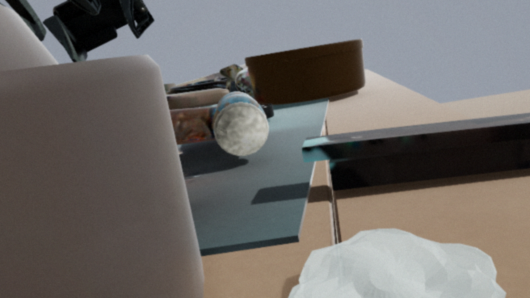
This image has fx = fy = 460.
required jaw opening for the brown round tub - 1.8 in
physical length of the brown round tub - 4.2 in
nearest to cam (the brown round tub|the black metal bar) - the black metal bar
